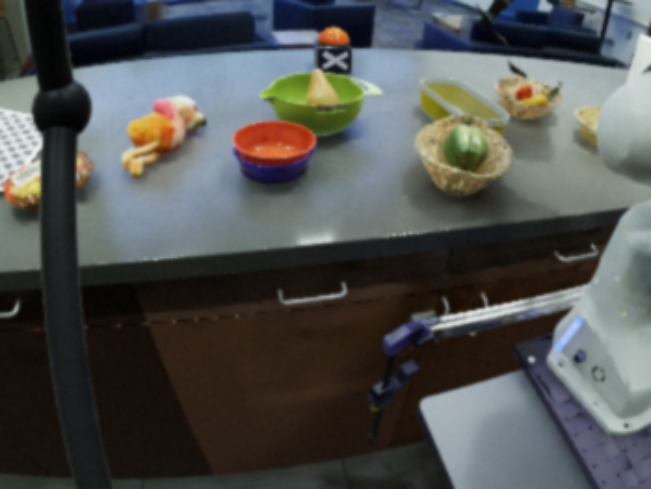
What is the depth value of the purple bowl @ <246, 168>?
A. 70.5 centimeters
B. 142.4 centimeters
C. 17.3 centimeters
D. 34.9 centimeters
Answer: A. 70.5 centimeters
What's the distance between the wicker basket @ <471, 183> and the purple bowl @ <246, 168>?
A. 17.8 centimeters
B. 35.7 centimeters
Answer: B. 35.7 centimeters
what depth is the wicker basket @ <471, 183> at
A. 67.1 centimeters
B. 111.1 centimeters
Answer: A. 67.1 centimeters
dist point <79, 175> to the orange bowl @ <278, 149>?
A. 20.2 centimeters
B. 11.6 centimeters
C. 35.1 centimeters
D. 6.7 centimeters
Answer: C. 35.1 centimeters
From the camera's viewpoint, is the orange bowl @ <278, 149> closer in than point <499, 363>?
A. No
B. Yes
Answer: B. Yes
